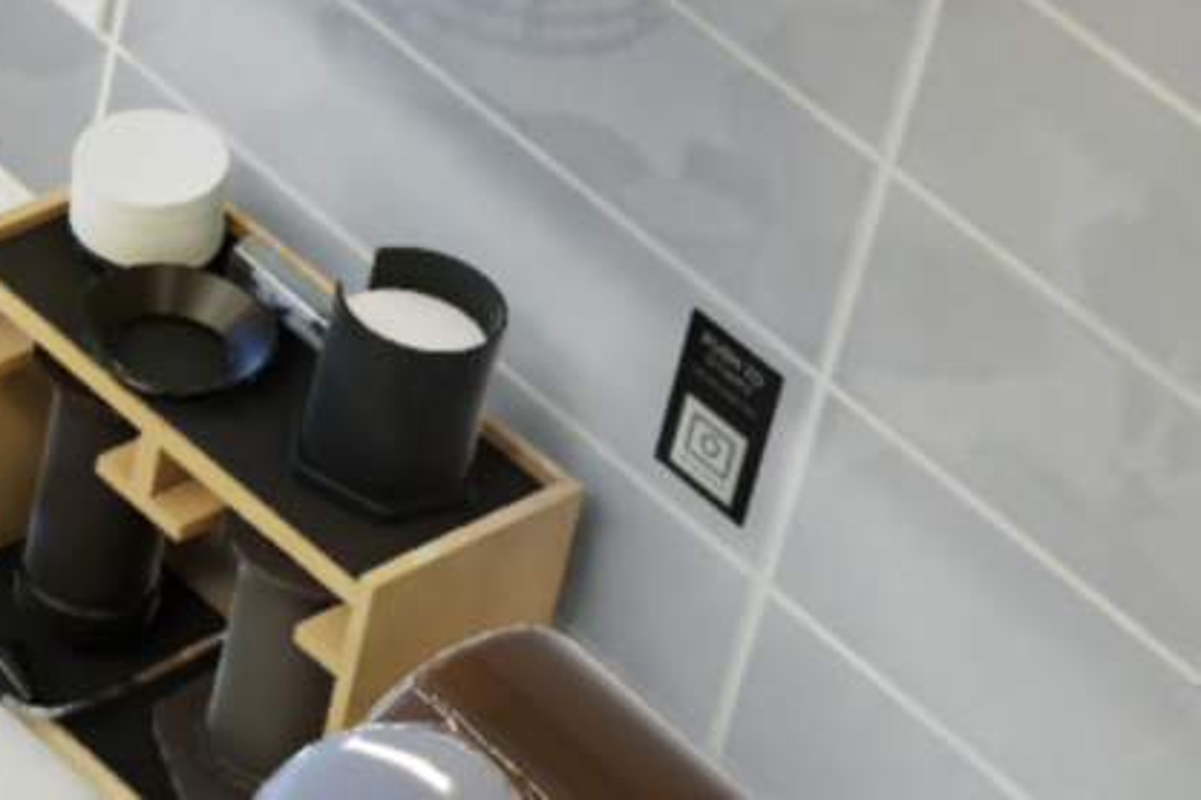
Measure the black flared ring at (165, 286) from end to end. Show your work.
Actual span: about 8.1 cm
Edge pixels: (77, 332), (276, 332)
Apparent span = 276 - 77 = 199 px
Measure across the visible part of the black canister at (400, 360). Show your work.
Actual span: about 11.0 cm
Edge pixels: (370, 523), (422, 247)
Apparent span = sqrt((422 - 370)^2 + (523 - 247)^2) = 281 px
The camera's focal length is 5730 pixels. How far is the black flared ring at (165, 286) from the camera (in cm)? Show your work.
Distance = focal length * actual span / apparent span = 5730 * 8.1 / 199 = 233.2 cm
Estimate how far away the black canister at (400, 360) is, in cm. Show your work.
Distance = focal length * actual span / apparent span = 5730 * 11.0 / 281 = 224.3 cm
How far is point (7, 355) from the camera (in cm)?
232.7
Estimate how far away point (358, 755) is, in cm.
213.0
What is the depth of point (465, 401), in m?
2.20
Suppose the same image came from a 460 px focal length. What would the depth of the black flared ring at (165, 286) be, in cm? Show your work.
Distance = focal length * actual span / apparent span = 460 * 8.1 / 199 = 18.7 cm
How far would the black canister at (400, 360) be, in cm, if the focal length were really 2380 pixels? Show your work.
Distance = focal length * actual span / apparent span = 2380 * 11.0 / 281 = 93.2 cm
